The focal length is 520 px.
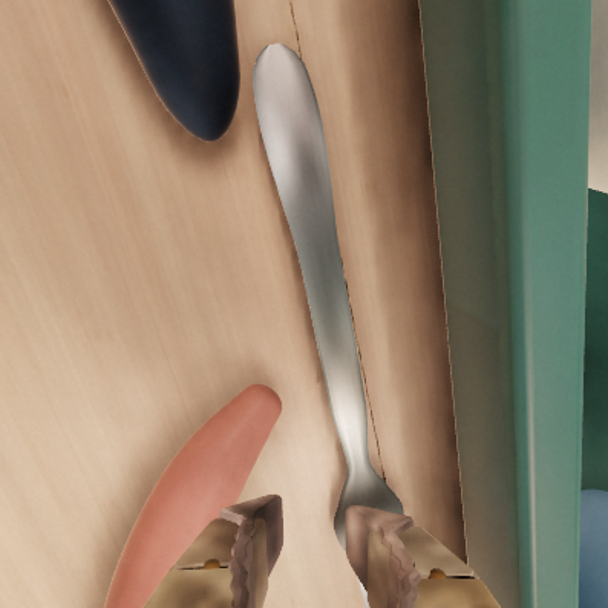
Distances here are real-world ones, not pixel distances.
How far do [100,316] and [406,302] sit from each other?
9.2 cm

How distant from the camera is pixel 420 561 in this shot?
4.05 inches

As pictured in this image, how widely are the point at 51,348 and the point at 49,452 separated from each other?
3.3cm

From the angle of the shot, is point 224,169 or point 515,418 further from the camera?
point 224,169

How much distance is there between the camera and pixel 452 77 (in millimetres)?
131

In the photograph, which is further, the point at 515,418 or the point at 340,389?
the point at 340,389

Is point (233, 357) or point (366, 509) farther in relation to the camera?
point (233, 357)

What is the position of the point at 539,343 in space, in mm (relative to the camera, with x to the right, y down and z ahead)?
(45, 8, 96)

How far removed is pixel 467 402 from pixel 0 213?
14.0 centimetres

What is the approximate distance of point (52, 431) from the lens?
160mm

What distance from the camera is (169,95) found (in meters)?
0.128

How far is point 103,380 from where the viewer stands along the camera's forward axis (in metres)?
0.159

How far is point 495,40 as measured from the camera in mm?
86

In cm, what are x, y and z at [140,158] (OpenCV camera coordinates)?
(-4.2, -3.7, 14.7)

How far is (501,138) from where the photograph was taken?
0.089 meters

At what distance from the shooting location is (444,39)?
0.430 feet

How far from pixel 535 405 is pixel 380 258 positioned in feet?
0.250
